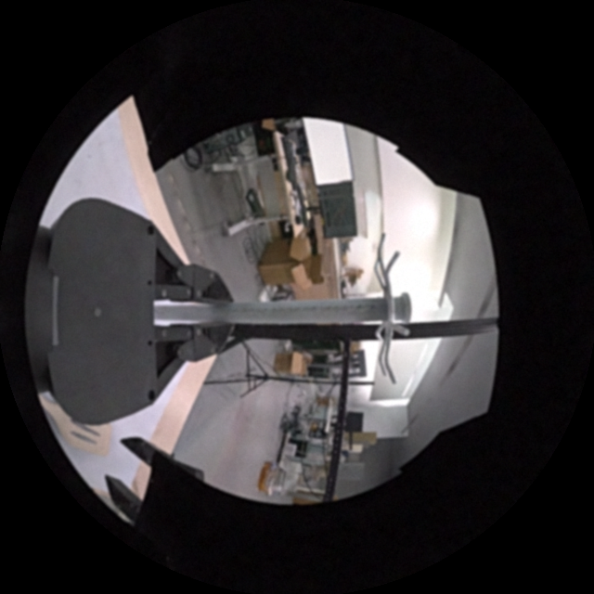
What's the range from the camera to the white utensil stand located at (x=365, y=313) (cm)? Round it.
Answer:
around 15cm
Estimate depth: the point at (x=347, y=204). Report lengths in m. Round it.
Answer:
around 1.59m
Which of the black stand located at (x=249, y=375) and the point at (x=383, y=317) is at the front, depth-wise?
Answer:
the point at (x=383, y=317)
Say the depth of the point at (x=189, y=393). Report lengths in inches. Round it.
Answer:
around 18in
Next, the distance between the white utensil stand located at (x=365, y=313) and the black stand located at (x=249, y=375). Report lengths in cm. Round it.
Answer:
around 162cm
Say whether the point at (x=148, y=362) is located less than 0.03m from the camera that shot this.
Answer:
no
